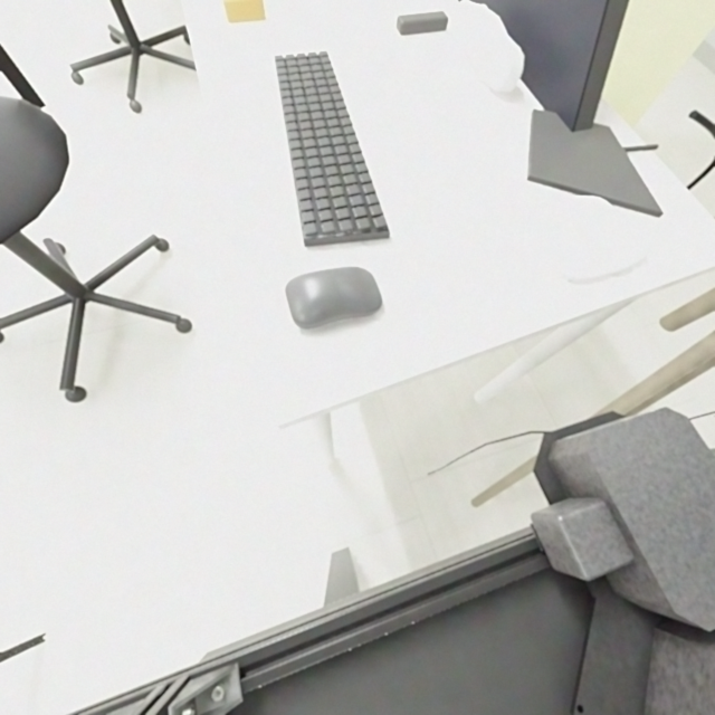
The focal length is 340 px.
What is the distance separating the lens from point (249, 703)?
21.8cm

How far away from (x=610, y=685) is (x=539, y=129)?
59.3 cm

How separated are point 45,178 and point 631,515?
98.6cm

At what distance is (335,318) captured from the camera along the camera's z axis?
0.336m

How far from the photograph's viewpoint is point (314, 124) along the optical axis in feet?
1.440

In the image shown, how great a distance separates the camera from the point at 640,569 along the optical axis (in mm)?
203

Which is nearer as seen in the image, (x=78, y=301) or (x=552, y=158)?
(x=552, y=158)

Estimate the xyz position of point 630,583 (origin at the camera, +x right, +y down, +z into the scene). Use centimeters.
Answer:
(17.2, 14.3, 21.4)

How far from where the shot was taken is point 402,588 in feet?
0.759

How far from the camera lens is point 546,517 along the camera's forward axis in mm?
223

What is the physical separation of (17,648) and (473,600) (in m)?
1.044

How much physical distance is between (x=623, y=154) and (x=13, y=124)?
1.089 m

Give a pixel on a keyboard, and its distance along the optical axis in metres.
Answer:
(314, 116), 0.444 metres

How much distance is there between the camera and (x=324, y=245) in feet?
1.263

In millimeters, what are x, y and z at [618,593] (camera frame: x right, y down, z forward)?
(175, 158, 227)

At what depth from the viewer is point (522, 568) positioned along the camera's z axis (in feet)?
0.779

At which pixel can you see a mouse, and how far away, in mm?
[343, 287], 328 mm

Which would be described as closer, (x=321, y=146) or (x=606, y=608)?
(x=606, y=608)

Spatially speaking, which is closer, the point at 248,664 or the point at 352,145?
the point at 248,664
